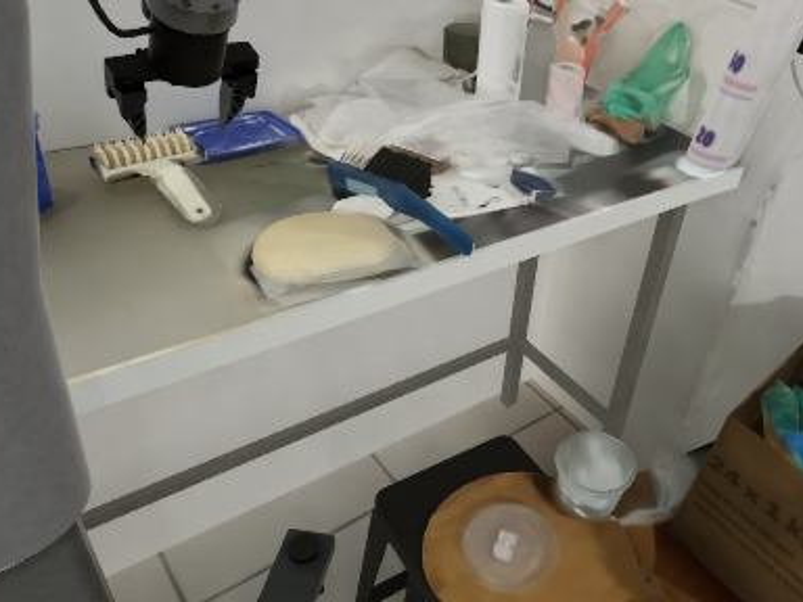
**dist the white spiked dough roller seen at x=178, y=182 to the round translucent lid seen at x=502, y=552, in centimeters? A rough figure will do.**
64

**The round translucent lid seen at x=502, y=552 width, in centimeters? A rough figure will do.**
12

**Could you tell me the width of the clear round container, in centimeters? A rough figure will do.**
12

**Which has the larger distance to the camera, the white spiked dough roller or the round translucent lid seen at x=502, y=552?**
round translucent lid

